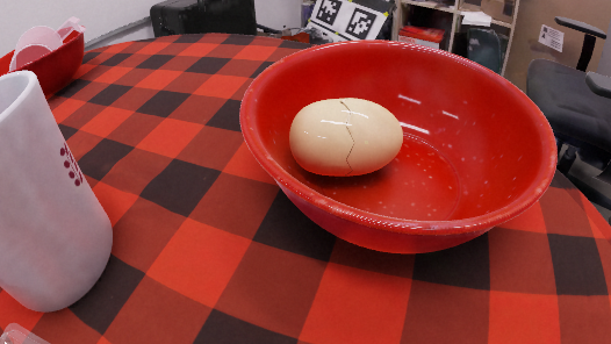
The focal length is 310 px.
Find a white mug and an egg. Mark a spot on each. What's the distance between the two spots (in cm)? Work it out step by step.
White mug: at (0, 169), depth ≈ 7.8 cm
Egg: at (372, 117), depth ≈ 15.7 cm
Offset across the image ≈ 14.7 cm
Depth offset = 15.7 - 7.8 = 7.9 cm
Straight-line distance = sqrt(offset across the image^2 + depth offset^2) = sqrt(14.7^2 + 7.9^2) = 16.7 cm
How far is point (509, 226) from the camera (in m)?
0.141
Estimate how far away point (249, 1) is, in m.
1.402
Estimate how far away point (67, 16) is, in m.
0.975
